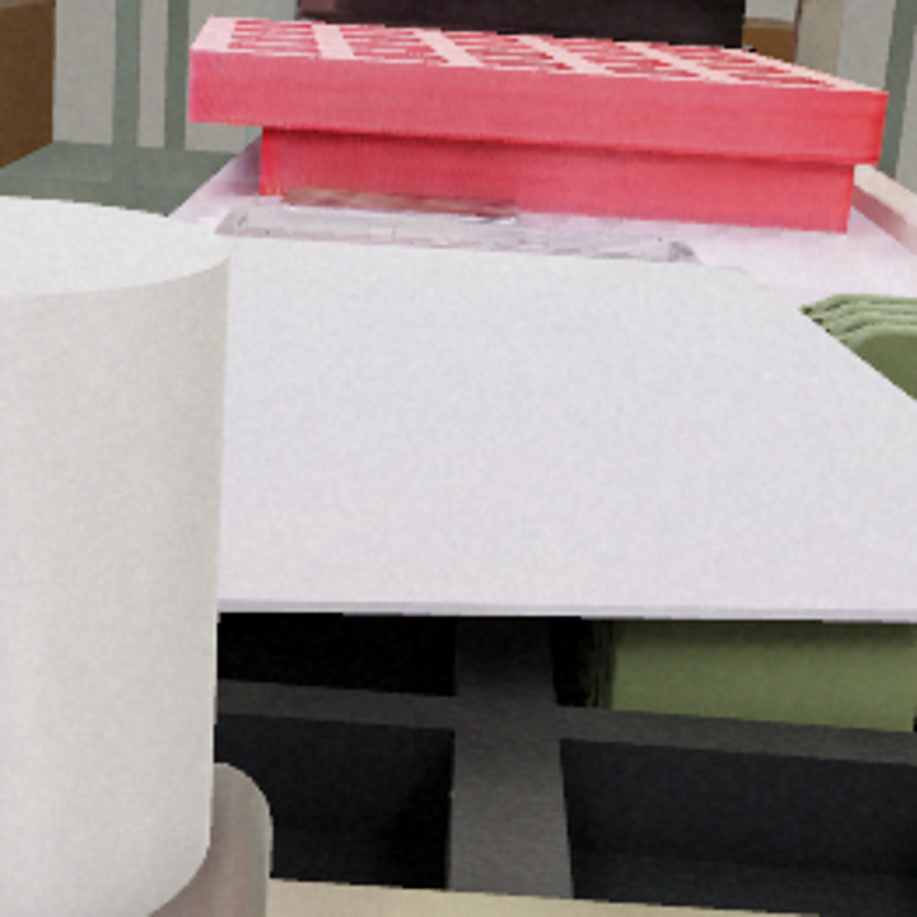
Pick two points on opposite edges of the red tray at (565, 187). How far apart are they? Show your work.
Physical size ~ 33.4 cm
Edge pixels: (262, 161), (850, 198)
Size in pixels = sqrt((850 - 262)**2 + (198 - 161)**2) = 589 px
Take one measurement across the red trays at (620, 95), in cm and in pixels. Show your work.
Physical size ~ 38.7 cm
Edge pixels: (189, 68), (884, 112)
Size in pixels = sqrt((884 - 189)**2 + (112 - 68)**2) = 696 px
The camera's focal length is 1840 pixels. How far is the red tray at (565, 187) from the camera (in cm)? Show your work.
Depth = focal length * physical size / size in pixels = 1840 * 33.4 / 589 = 104.3 cm
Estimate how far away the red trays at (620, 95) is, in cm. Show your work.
Depth = focal length * physical size / size in pixels = 1840 * 38.7 / 696 = 102.3 cm
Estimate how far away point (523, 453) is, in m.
0.348
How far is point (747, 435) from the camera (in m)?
0.370
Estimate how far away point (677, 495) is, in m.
0.328
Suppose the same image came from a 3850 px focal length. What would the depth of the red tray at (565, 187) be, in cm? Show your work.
Depth = focal length * physical size / size in pixels = 3850 * 33.4 / 589 = 218.3 cm
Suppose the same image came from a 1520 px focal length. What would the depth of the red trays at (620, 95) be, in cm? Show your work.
Depth = focal length * physical size / size in pixels = 1520 * 38.7 / 696 = 84.5 cm
